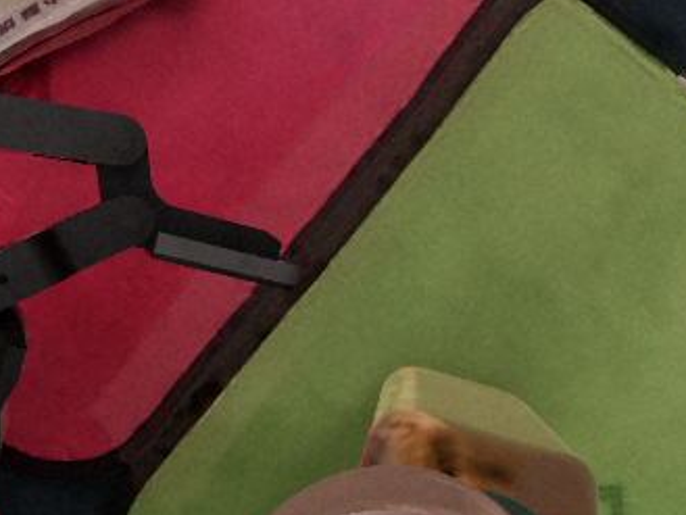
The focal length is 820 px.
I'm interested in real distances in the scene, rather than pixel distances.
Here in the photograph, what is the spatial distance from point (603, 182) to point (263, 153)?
0.134m

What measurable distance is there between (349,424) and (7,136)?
17.6 cm

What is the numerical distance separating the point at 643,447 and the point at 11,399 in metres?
0.246

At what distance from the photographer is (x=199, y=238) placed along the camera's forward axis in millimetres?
210

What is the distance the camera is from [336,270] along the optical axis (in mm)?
322

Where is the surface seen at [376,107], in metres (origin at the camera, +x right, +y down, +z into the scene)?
(0.013, -0.059, 0.323)

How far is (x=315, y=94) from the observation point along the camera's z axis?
32.5 centimetres

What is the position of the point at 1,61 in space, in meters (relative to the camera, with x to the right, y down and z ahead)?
(-0.122, -0.070, 0.306)

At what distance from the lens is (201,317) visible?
32.5cm

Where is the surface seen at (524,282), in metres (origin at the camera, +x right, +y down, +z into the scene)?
(0.071, 0.010, 0.316)

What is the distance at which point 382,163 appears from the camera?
322 millimetres

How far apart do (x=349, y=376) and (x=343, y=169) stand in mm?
81

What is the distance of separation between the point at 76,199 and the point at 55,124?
14.2 cm

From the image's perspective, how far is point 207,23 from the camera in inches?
12.92

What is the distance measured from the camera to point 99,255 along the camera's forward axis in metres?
0.199

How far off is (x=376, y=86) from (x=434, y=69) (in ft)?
0.078

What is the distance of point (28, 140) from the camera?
0.631 feet

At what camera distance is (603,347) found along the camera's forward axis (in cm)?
31.2
